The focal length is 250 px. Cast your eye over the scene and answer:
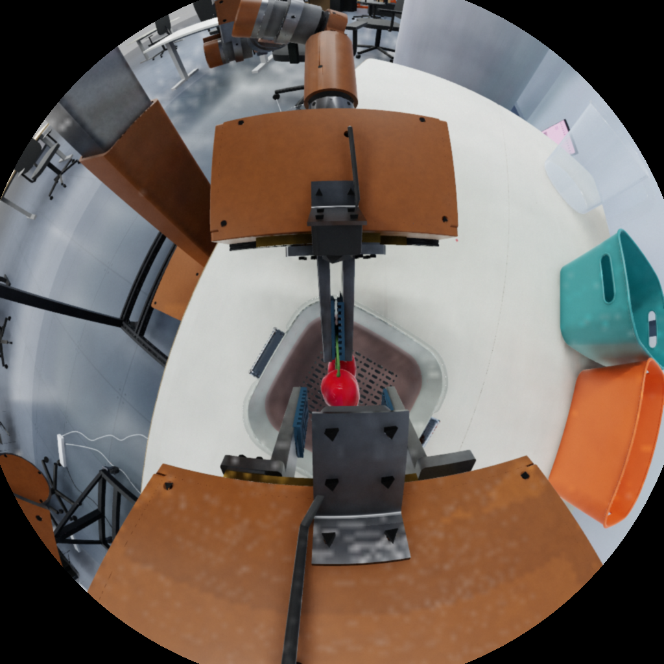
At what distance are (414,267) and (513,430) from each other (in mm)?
269

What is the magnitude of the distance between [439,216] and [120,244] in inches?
72.97

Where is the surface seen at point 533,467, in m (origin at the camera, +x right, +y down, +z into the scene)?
(0.084, 0.056, 0.067)

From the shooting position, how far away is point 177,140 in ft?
0.985

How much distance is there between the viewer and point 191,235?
1.610ft

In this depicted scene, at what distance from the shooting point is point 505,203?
307 millimetres

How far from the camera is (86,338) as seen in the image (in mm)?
1058

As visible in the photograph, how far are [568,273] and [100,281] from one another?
2.126 metres

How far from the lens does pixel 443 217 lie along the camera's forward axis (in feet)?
0.431

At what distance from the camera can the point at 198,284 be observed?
0.940 ft

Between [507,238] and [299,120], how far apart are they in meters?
0.348

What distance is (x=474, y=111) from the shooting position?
34.7 cm

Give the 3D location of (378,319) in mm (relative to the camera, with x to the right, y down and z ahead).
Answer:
(39, -11, 205)

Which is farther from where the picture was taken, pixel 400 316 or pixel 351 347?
pixel 400 316

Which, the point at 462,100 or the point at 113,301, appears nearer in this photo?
the point at 462,100

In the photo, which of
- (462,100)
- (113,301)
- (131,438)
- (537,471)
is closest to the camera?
(537,471)

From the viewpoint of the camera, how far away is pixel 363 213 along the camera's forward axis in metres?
0.132
